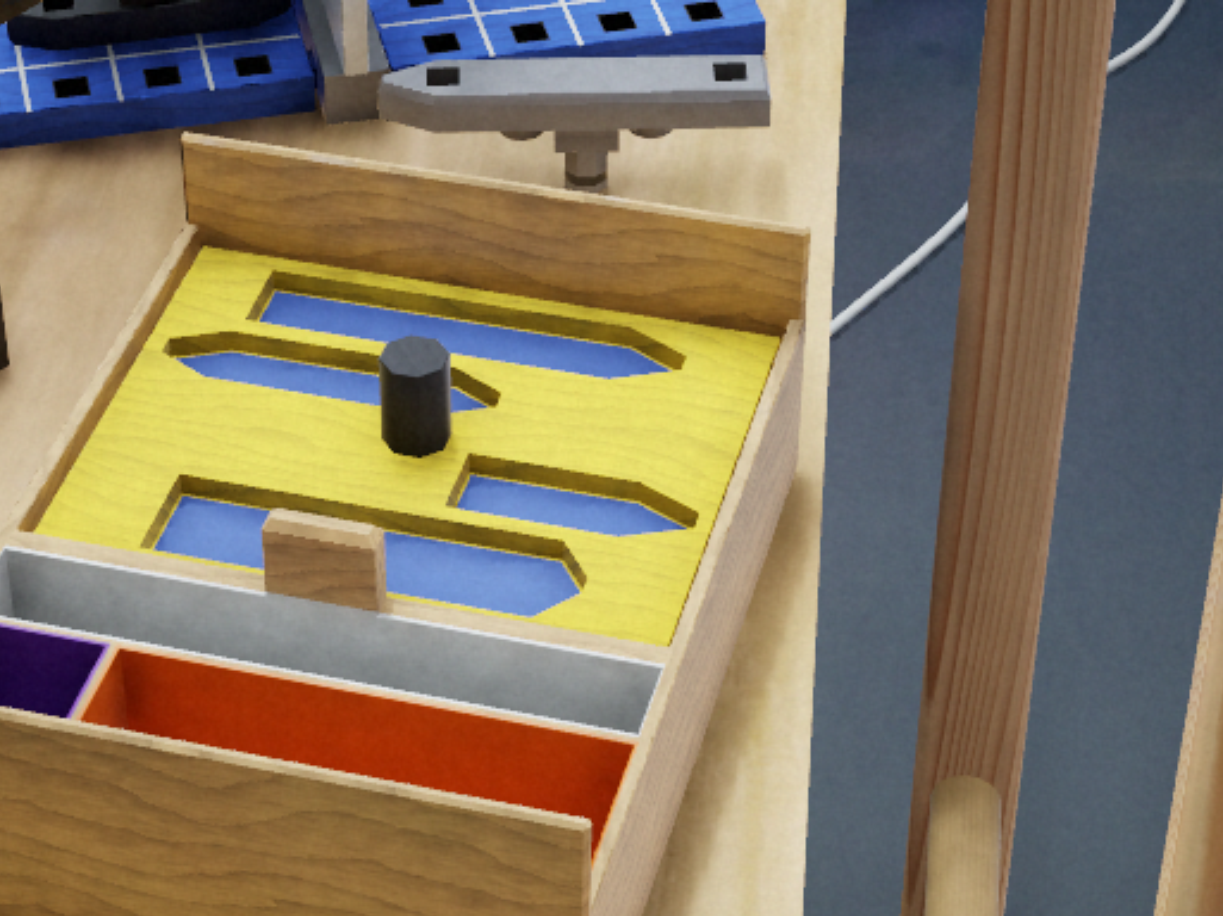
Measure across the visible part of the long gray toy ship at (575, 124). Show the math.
Actual span ≈ 8.1 cm
Edges: (414, 127), (769, 121)
Span in the image = √((769 - 414)² + (127 - 121)²) = 355 px
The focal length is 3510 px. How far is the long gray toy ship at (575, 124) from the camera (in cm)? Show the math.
Distance from the camera = focal length · actual span / span in the image = 3510 · 8.1 / 355 = 80.1 cm
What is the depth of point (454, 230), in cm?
72.6
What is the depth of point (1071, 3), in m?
1.15
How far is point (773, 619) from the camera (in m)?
0.71
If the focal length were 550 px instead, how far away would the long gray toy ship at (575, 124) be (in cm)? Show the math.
Distance from the camera = focal length · actual span / span in the image = 550 · 8.1 / 355 = 12.5 cm
